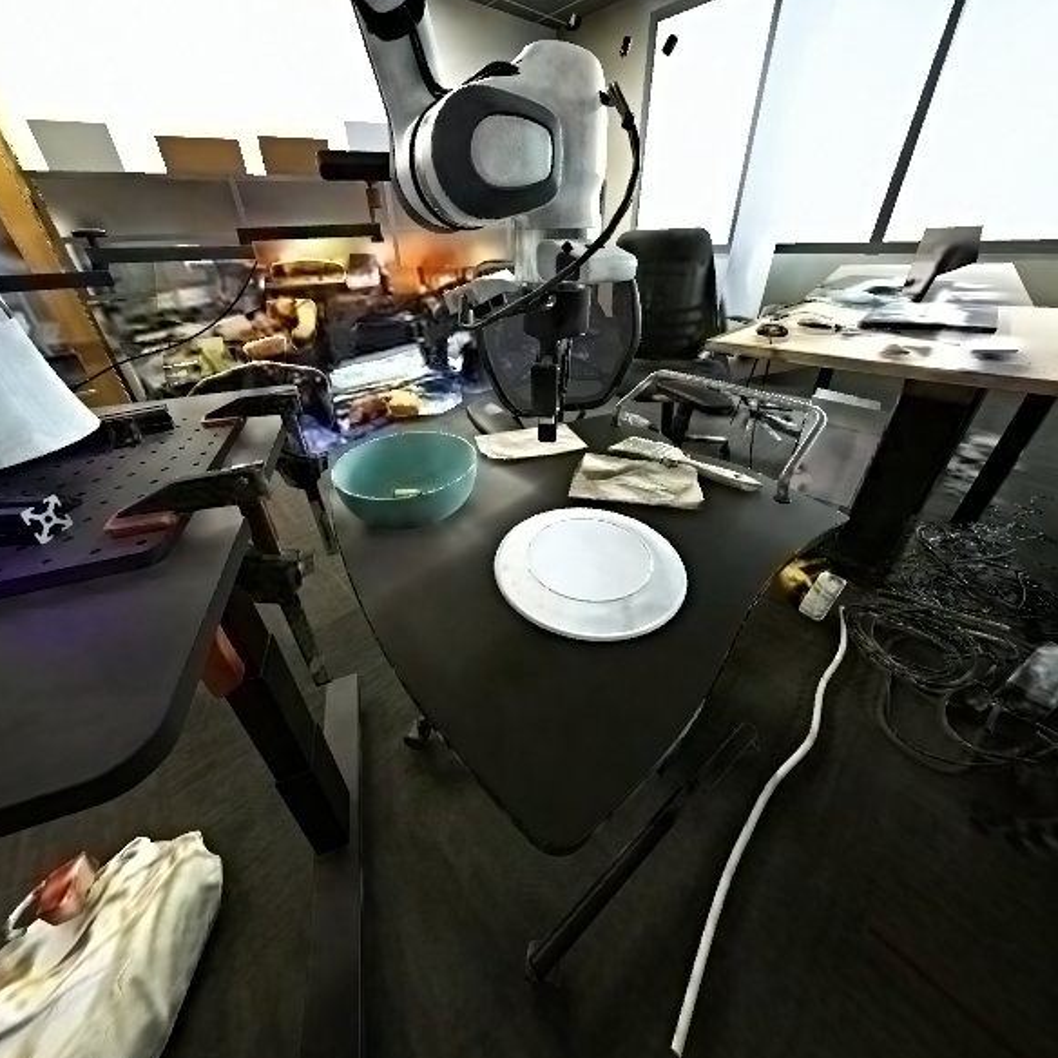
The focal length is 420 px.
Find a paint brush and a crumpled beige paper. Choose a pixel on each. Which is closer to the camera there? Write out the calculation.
Paint brush: pixel (665, 455), depth: about 59.9 cm
Crumpled beige paper: pixel (624, 484), depth: about 53.9 cm
Compare the depths: 53.9 < 59.9
Answer: crumpled beige paper
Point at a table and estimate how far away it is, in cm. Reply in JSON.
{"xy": [580, 915], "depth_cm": 62.6}
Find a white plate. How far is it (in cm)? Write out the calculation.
Position in the image: (564, 571)
Opposite edges: (494, 574), (686, 574)
Size in pixels = 686 - 494 = 192 px
Physical size: about 18.7 cm
Depth = focal length * physical size / size in pixels = 420 * 18.7 / 192 = 40.9 cm
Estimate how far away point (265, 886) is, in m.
0.74
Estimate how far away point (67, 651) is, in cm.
21.8
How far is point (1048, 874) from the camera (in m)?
0.72
